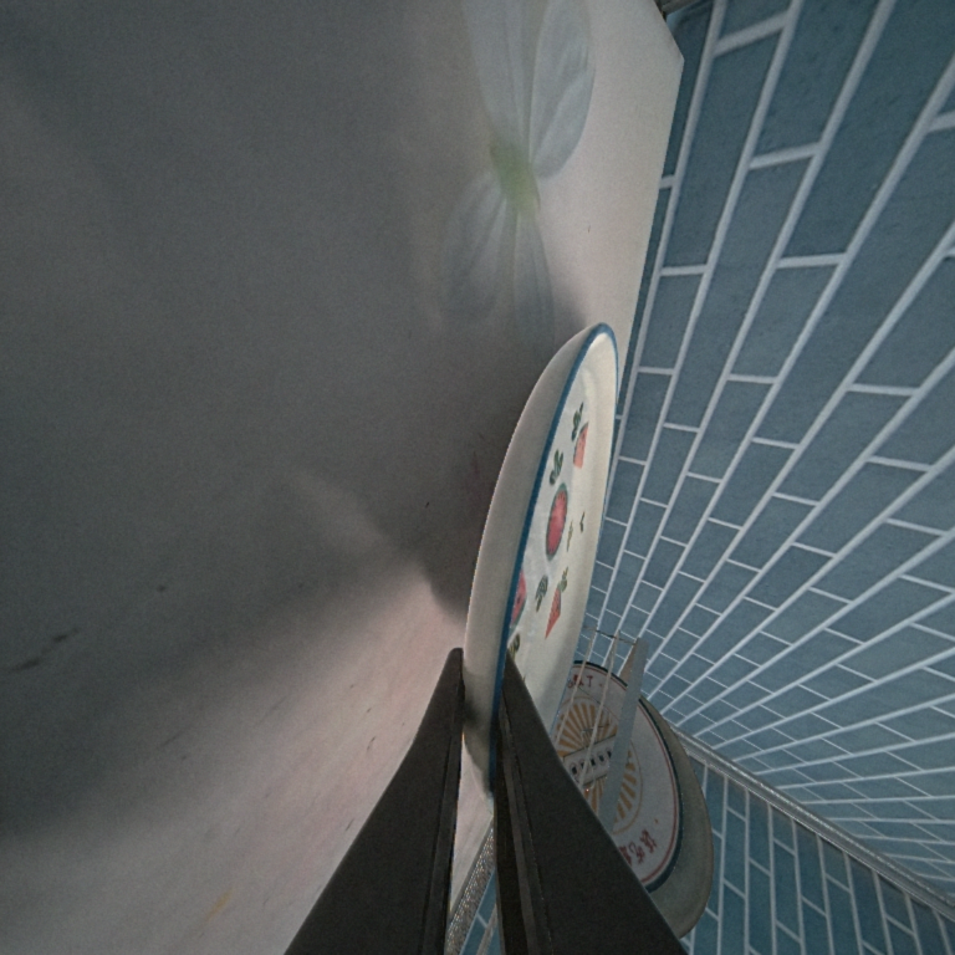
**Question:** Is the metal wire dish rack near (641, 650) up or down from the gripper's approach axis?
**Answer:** down

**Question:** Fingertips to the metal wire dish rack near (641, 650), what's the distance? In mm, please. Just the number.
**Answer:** 379

